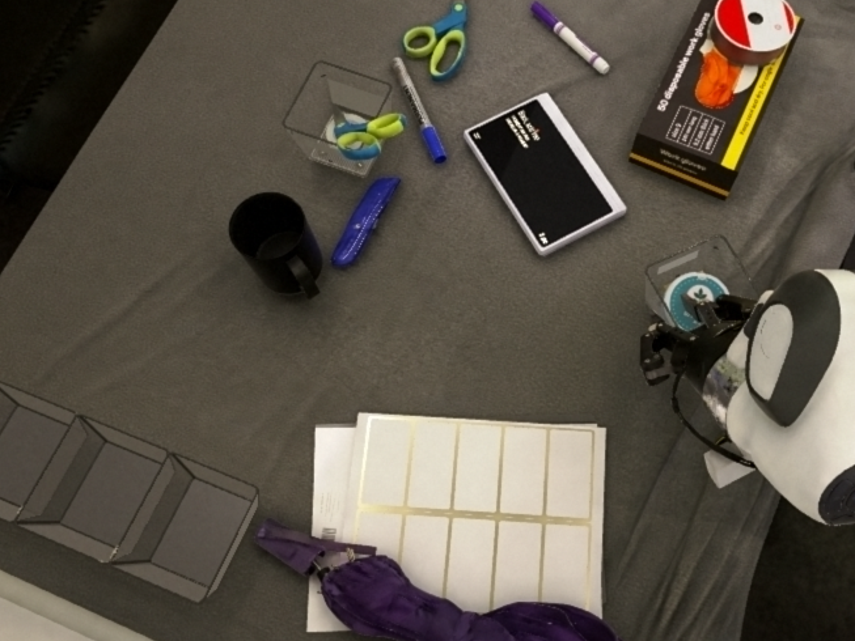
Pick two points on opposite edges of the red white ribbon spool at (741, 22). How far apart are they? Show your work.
Real size ≈ 9.6 cm
Opposite edges: (714, 9), (786, 45)
Size in pixels = √((786 - 714)² + (45 - 9)²) = 80 px
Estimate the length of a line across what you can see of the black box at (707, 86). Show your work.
Real size ≈ 12.9 cm
Opposite edges: (667, 69), (765, 111)
Size in pixels = √((765 - 667)² + (111 - 69)²) = 107 px
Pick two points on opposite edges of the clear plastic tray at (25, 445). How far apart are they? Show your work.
Real size ≈ 13.0 cm
Opposite edges: (64, 547), (115, 427)
Size in pixels = √((115 - 64)² + (547 - 427)²) = 130 px
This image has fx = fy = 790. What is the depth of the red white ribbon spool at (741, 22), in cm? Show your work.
Depth = focal length · real size / size in pixels = 790 · 9.6 / 80 = 94.8 cm
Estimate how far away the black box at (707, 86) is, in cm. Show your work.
Depth = focal length · real size / size in pixels = 790 · 12.9 / 107 = 95.2 cm
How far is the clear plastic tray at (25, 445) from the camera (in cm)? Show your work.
Depth = focal length · real size / size in pixels = 790 · 13.0 / 130 = 79.0 cm
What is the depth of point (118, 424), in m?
0.89
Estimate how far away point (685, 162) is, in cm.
94.3
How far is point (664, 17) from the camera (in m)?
1.05
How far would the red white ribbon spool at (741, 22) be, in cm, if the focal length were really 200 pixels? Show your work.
Depth = focal length · real size / size in pixels = 200 · 9.6 / 80 = 24.0 cm
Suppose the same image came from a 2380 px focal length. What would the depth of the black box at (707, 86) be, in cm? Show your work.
Depth = focal length · real size / size in pixels = 2380 · 12.9 / 107 = 286.9 cm
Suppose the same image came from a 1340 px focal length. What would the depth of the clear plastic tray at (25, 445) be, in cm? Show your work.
Depth = focal length · real size / size in pixels = 1340 · 13.0 / 130 = 134.0 cm
